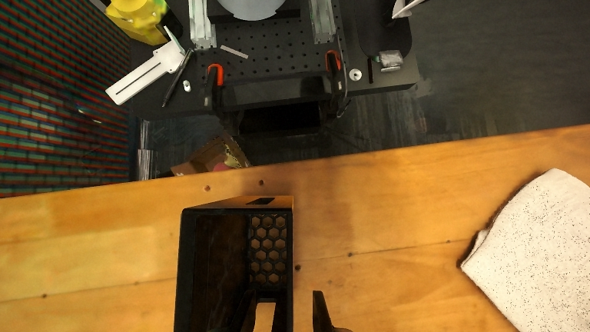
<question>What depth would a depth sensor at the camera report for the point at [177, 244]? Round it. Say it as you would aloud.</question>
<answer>Ten inches</answer>
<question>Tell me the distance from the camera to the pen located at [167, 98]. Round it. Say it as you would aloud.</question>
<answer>Thirteen inches</answer>
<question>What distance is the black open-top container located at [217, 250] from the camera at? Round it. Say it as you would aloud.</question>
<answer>Six inches</answer>
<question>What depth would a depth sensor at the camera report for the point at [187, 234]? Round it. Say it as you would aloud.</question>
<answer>Five inches</answer>
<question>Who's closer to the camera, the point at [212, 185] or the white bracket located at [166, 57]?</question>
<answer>The point at [212, 185]</answer>
